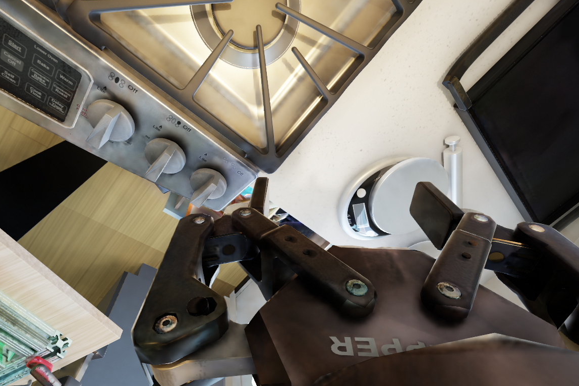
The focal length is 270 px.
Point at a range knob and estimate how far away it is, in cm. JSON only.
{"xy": [170, 156], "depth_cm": 32.7}
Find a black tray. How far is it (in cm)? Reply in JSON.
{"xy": [546, 148], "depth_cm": 48.9}
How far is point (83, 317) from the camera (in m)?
0.489
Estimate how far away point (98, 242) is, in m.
1.388
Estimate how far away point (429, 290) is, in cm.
7.3
